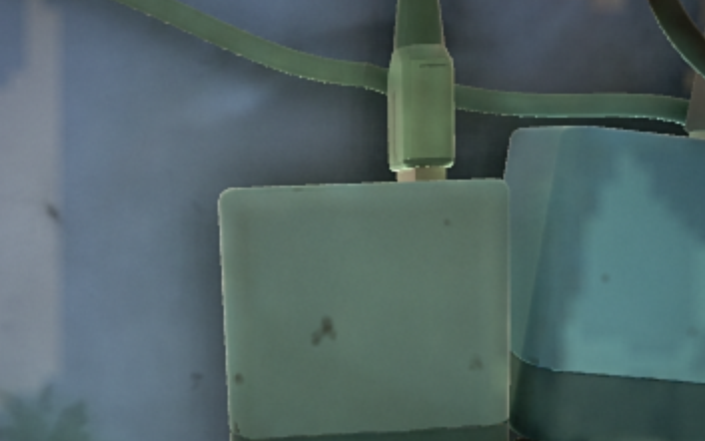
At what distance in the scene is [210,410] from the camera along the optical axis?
117 millimetres

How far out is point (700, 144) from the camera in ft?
0.315

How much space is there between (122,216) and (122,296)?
1.4 centimetres

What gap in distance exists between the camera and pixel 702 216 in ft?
0.318

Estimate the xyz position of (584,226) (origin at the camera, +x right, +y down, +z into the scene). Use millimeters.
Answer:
(31, 1, 95)

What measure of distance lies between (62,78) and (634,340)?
0.094m

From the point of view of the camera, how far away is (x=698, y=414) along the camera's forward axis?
10.1 centimetres

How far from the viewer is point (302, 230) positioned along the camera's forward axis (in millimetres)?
89

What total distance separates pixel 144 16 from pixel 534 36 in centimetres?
6.2

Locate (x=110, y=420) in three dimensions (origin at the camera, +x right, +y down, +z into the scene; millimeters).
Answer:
(-42, 35, 114)

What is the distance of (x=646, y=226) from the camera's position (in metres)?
0.096

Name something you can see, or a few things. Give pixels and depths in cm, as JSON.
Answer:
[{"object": "green plug", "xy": [372, 370], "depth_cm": 9.1}, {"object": "green charging cable", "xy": [310, 64], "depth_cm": 10.9}]

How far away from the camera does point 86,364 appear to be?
112mm

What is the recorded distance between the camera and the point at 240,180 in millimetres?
113

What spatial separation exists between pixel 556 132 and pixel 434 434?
0.147ft
